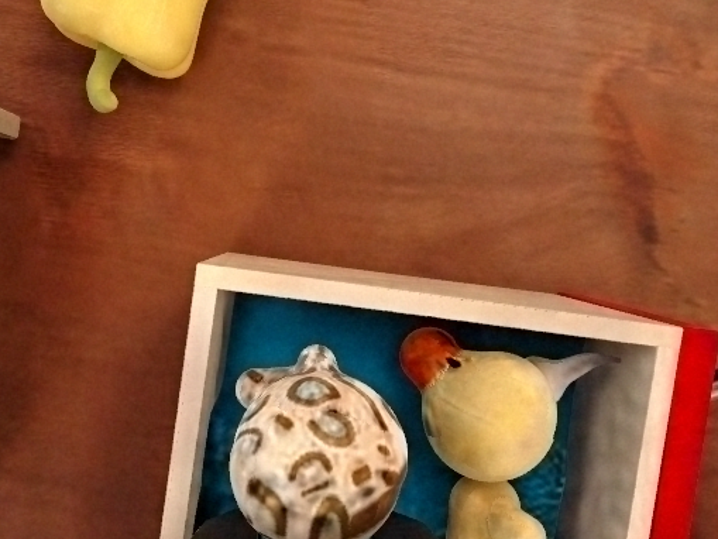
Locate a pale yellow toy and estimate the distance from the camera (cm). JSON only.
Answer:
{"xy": [483, 419], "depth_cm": 18.2}

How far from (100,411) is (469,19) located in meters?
0.18

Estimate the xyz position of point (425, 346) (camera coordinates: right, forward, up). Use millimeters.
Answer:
(16, 194, -19)

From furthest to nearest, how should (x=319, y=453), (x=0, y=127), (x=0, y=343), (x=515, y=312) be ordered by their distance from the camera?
(x=0, y=343) → (x=0, y=127) → (x=515, y=312) → (x=319, y=453)

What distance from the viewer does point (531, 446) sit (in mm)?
184

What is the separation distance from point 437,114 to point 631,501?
136mm

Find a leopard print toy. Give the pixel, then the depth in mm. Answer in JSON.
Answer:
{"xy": [308, 479], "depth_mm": 140}

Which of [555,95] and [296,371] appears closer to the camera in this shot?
[296,371]

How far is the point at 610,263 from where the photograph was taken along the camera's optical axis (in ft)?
0.88

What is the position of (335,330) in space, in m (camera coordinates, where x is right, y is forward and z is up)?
(-0.007, 0.206, -0.016)

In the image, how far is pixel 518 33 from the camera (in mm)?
261

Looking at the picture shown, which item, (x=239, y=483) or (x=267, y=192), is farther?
(x=267, y=192)

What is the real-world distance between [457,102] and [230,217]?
0.09 meters

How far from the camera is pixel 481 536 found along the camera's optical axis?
194mm

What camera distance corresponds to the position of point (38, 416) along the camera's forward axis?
25.4 centimetres

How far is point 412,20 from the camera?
258 mm

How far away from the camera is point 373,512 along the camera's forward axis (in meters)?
0.15

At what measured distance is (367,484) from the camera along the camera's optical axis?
0.468ft

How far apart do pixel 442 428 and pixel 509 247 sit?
95 millimetres
